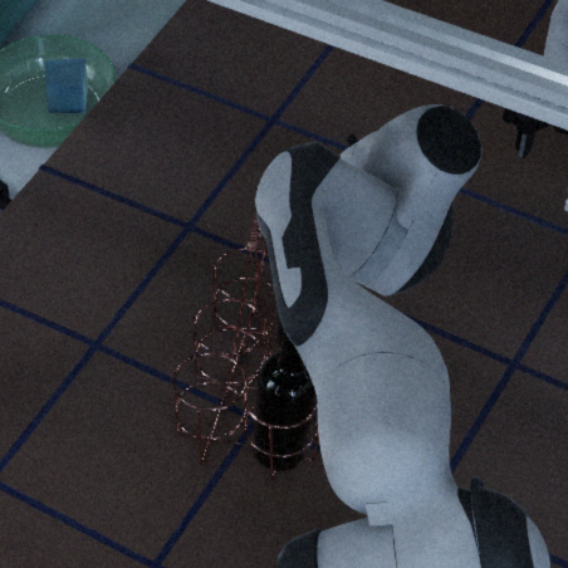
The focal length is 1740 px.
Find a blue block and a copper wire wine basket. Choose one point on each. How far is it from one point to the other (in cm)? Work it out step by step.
Blue block: pixel (68, 78), depth: about 260.0 cm
Copper wire wine basket: pixel (248, 331), depth: about 218.4 cm
Difference across the image: about 45.3 cm
Depth difference = 260.0 - 218.4 = 41.6 cm
Distance = sqrt(difference across the image^2 + depth difference^2) = sqrt(45.3^2 + 41.6^2) = 61.5 cm
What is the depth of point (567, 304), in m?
2.258
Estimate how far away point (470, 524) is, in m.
1.347
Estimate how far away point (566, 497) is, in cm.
207.8
